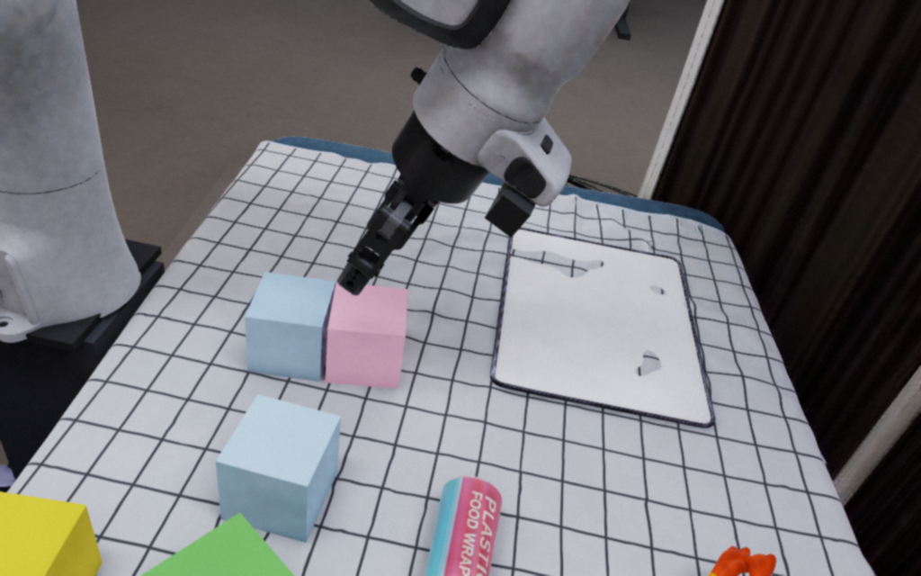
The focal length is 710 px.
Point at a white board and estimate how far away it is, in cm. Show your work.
Pixel: (567, 357)
Edges: (499, 305), (698, 344)
Size in pixels = sqrt((698 - 499)^2 + (344 - 305)^2) = 203 px
Physical size ≈ 23.1 cm
Distance = focal length * physical size / size in pixels = 710 * 23.1 / 203 = 80.8 cm
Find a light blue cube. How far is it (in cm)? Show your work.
Pixel: (300, 324)
Edges: (280, 376), (293, 275)
Size in pixels = sqrt((293 - 280)^2 + (376 - 275)^2) = 102 px
Physical size ≈ 9.7 cm
Distance = focal length * physical size / size in pixels = 710 * 9.7 / 102 = 67.5 cm
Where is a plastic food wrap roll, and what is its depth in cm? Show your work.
Pixel: (453, 556)
Edges: (435, 523), (496, 534)
Size in pixels = sqrt((496 - 435)^2 + (534 - 523)^2) = 62 px
Physical size ≈ 4.7 cm
Distance = focal length * physical size / size in pixels = 710 * 4.7 / 62 = 53.8 cm
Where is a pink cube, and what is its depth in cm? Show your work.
Pixel: (354, 331)
Edges: (362, 386), (370, 285)
Size in pixels = sqrt((370 - 362)^2 + (386 - 285)^2) = 101 px
Physical size ≈ 9.8 cm
Distance = focal length * physical size / size in pixels = 710 * 9.8 / 101 = 68.9 cm
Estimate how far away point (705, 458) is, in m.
0.677
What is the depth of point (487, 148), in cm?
50.1
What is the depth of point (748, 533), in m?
0.615
